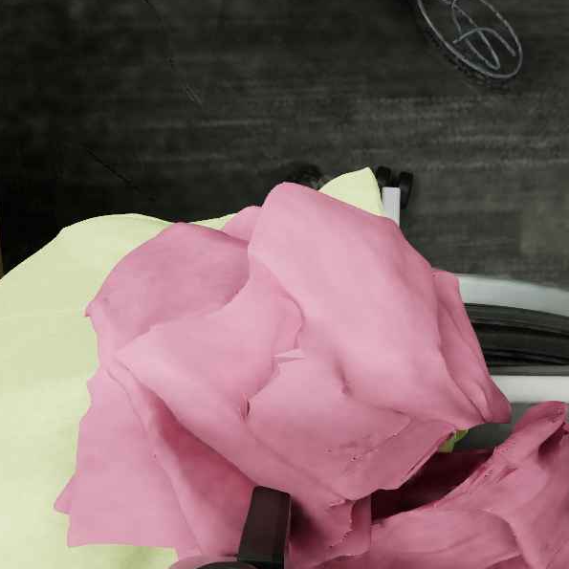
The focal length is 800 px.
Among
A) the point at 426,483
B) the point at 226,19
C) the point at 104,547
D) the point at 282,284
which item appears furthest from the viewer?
the point at 226,19

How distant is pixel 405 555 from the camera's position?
6.69 inches

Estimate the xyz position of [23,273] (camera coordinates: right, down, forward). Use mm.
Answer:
(-89, -4, 283)

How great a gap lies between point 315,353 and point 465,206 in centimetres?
114.7

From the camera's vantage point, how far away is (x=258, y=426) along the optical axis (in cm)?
14.7

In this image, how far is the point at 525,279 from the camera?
126.6 cm

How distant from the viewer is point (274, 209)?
17.2 centimetres

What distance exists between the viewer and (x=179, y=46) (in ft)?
4.014

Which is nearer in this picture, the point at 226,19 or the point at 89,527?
the point at 89,527

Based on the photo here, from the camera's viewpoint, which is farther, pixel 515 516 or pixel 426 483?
pixel 426 483

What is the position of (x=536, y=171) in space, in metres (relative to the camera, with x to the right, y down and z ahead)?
(0.398, -0.178, 1.233)

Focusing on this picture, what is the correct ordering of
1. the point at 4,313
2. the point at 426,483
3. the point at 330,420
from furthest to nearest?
the point at 4,313 → the point at 426,483 → the point at 330,420

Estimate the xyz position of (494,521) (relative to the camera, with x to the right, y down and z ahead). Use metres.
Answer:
(0.043, 0.048, 0.161)

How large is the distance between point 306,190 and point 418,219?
43.31 inches

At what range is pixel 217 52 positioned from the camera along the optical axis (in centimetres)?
122.2

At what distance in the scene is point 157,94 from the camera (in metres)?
1.238

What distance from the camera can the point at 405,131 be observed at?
4.040 ft

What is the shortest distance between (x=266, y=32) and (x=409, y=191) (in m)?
0.325

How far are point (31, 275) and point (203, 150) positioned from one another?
0.993 meters

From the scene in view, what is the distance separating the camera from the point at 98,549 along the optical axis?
0.211 metres

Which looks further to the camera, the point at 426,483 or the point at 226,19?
the point at 226,19

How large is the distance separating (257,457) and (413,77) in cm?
113.9

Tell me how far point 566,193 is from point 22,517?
3.842 feet
